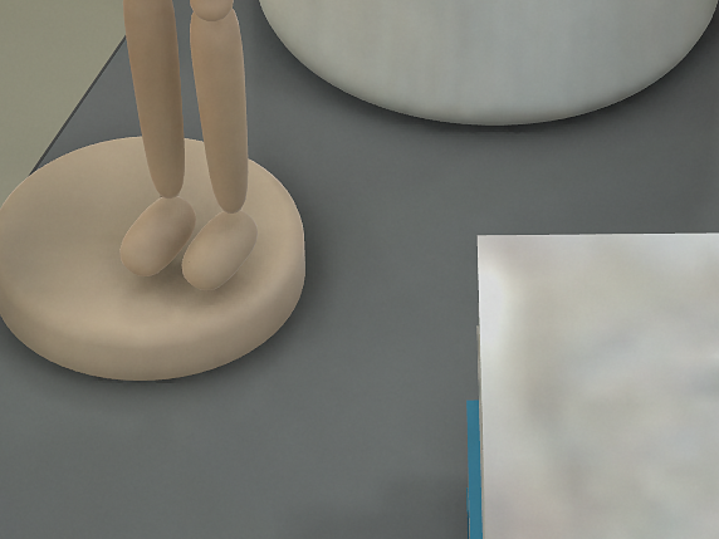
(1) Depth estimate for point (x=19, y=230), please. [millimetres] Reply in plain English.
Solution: It's 1037 mm away.
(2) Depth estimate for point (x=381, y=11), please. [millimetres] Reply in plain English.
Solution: It's 1070 mm away.
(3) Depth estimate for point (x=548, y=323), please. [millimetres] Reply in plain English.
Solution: It's 907 mm away.
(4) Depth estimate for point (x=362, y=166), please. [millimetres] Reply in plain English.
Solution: It's 1077 mm away.
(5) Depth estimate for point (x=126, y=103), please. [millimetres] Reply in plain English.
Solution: It's 1097 mm away.
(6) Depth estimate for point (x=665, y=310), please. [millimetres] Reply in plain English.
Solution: It's 909 mm away.
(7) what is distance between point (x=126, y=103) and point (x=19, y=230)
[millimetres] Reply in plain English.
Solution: It comes to 73 mm.
